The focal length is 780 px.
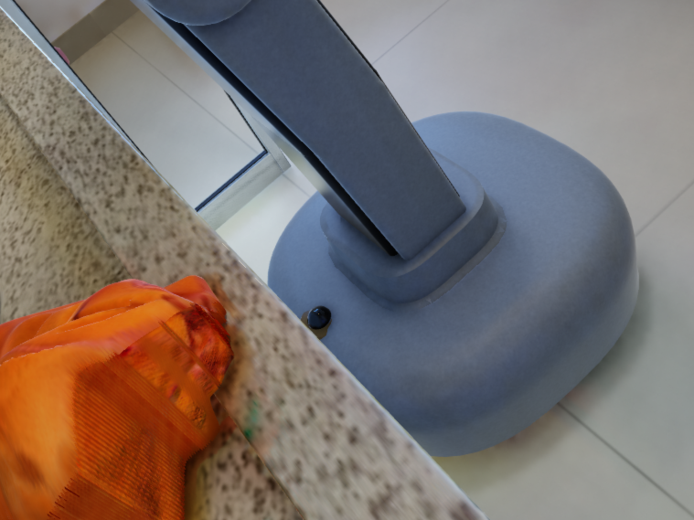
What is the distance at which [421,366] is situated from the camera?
1119 millimetres

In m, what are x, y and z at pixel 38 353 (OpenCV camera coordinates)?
(-0.120, 0.036, 0.301)

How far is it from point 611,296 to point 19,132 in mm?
852

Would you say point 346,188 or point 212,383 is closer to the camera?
point 212,383

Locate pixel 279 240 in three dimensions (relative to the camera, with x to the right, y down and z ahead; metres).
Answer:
(-0.122, -0.035, 1.409)

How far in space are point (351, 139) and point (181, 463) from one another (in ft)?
2.150

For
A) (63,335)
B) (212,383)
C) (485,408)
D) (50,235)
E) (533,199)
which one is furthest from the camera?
(533,199)

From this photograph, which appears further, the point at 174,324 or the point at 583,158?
the point at 583,158

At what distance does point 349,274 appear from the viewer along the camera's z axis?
1.258 meters

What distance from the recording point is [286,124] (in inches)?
35.56

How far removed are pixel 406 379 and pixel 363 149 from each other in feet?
1.138

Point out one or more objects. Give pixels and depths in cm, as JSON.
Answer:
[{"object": "orange cloth", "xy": [41, 456], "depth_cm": 28.4}]

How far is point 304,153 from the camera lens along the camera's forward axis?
3.169 ft

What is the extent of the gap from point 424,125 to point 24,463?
1206 millimetres

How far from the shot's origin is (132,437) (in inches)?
12.62

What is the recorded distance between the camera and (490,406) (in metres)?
1.123

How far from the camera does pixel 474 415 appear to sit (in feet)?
3.696

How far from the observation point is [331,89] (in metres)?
0.906
